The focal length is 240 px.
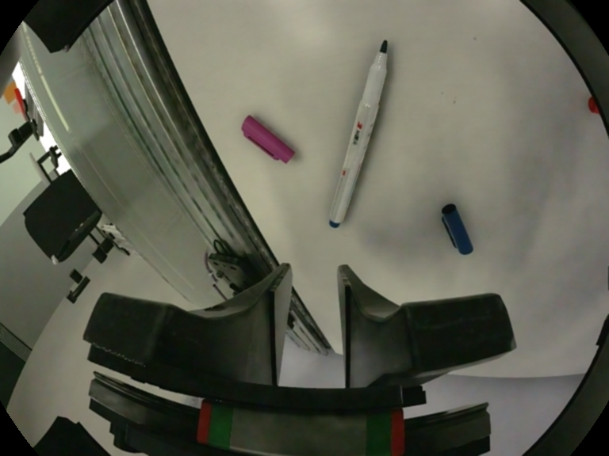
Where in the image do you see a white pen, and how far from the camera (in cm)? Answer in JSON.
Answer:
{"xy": [358, 152], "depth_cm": 13.2}

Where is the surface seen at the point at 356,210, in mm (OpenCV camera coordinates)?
(39, -13, 178)

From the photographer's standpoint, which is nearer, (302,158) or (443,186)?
(443,186)

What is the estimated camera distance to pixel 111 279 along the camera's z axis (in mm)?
1367

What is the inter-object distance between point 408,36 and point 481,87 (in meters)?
0.044

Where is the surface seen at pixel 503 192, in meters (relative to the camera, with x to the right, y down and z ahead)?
(0.125, -0.022, 0.114)

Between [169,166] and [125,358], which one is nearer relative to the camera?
[125,358]

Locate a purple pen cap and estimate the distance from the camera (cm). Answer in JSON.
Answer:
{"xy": [260, 134], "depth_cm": 15.0}

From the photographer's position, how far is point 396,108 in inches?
4.44

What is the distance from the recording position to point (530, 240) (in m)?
0.122

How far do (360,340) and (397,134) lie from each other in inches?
4.30

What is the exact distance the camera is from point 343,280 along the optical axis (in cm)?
11.3

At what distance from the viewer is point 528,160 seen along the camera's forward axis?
0.302 ft

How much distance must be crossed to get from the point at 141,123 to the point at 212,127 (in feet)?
0.356

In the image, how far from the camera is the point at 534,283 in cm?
14.3

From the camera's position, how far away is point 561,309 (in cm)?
14.2

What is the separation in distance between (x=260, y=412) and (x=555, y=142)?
0.170 meters

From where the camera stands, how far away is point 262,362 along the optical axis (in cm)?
9.2

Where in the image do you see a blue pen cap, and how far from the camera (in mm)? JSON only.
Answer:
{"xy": [463, 241], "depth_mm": 140}

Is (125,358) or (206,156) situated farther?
(206,156)
